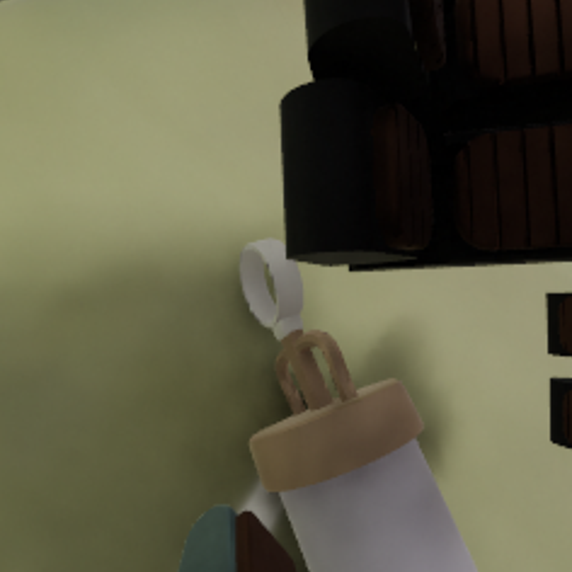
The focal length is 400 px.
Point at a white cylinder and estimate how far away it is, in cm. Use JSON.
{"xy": [398, 524], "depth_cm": 10.4}
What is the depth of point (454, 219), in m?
0.06
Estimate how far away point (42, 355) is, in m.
0.15
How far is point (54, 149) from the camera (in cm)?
18.4
